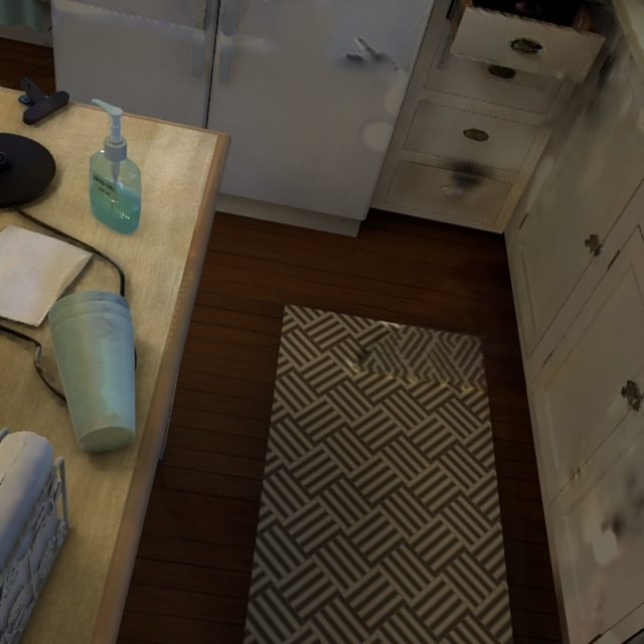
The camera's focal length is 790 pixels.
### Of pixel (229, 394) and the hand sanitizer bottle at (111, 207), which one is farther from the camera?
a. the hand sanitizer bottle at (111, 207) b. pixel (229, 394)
b. pixel (229, 394)

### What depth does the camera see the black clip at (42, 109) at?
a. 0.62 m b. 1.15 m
b. 1.15 m

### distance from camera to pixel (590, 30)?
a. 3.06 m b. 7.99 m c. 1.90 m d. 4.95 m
c. 1.90 m

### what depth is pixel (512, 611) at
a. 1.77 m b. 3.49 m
a. 1.77 m

